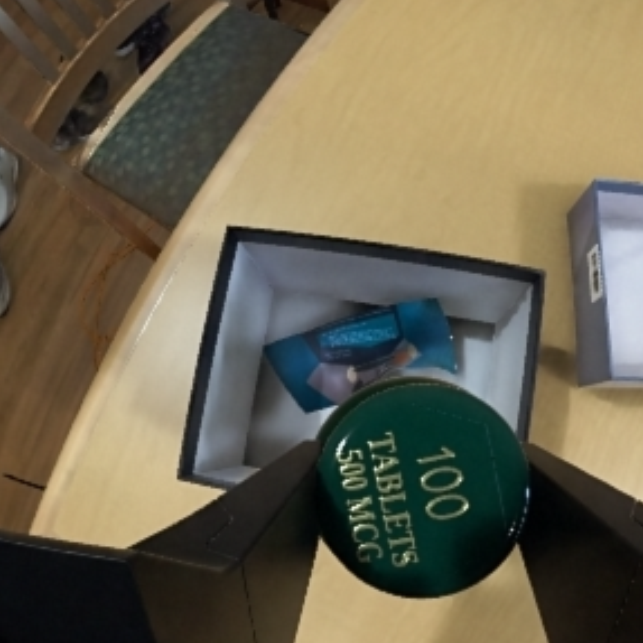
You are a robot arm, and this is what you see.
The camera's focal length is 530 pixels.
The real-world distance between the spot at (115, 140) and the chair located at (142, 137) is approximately 5.7 cm.
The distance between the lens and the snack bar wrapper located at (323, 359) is 32.7 cm.
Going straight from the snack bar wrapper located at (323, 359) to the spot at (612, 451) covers 20.0 cm.
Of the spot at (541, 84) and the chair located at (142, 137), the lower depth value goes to the spot at (541, 84).
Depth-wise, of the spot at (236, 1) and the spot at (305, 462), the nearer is the spot at (305, 462).
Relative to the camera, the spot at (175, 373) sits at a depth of 34.7 cm.
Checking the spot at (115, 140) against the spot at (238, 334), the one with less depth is the spot at (238, 334).
